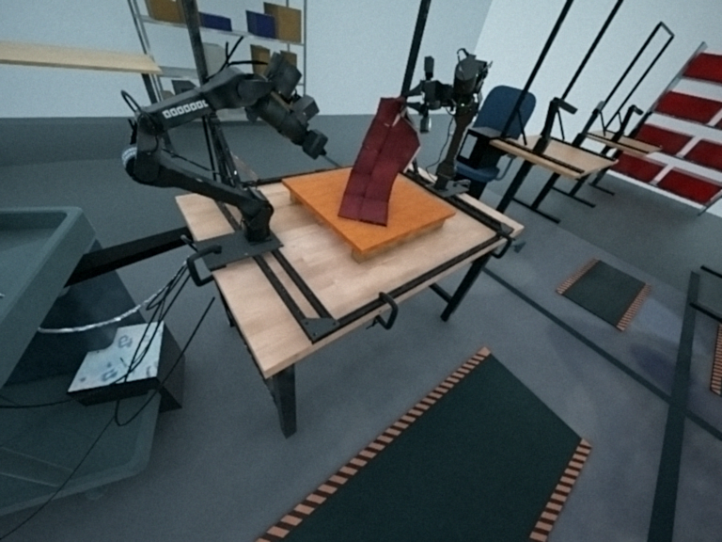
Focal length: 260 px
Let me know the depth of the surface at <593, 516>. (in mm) 1055 millimetres
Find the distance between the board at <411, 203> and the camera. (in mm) 994 millimetres
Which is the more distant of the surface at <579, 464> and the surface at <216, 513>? the surface at <579, 464>
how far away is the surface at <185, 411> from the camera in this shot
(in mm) 1089 millimetres
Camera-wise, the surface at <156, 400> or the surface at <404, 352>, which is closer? the surface at <156, 400>
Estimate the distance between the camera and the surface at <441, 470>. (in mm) 1075 millimetres
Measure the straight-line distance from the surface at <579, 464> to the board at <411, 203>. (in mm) 1410 millimetres
